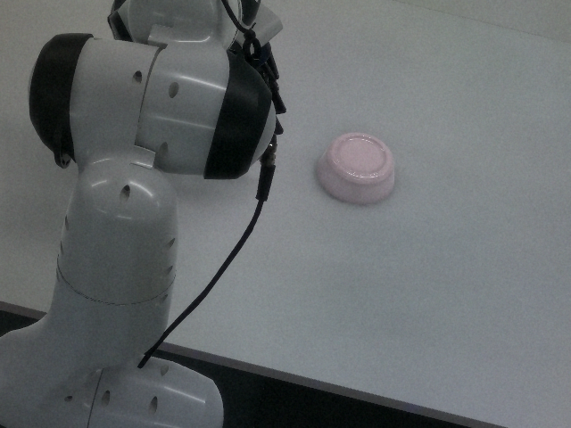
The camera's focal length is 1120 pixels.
Edge to edge, how wide is the pink bowl near (347, 163)? Measure in feet. ~0.4 feet
Looking at this photo, what's the depth of the pink bowl near (347, 163)? Measure in feet. ~5.4 feet
